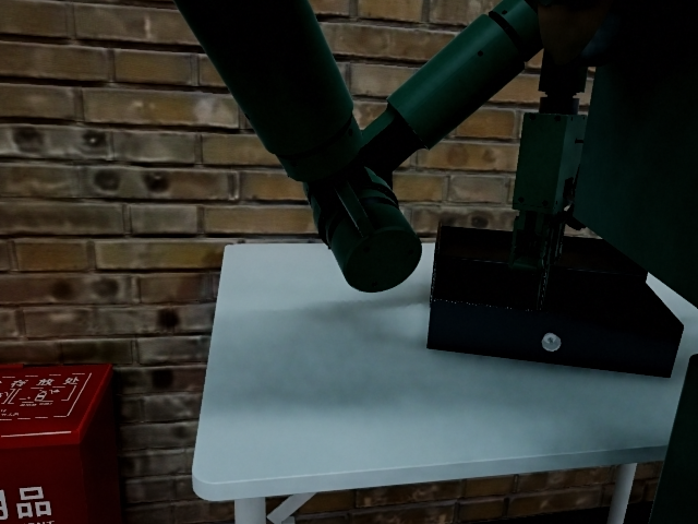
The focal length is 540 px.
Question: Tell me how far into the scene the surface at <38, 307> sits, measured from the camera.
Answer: 35.9 inches.

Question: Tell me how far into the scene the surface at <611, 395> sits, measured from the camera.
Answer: 19.5 inches.

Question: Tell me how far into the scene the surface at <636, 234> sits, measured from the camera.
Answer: 9.4 inches.

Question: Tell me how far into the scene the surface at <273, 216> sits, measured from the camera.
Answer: 36.8 inches.

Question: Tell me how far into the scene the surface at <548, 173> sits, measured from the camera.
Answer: 20.1 inches.

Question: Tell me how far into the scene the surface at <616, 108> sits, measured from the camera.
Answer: 10.8 inches.

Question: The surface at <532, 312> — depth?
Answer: 21.1 inches.

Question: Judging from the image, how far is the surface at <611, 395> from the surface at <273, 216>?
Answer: 24.0 inches.

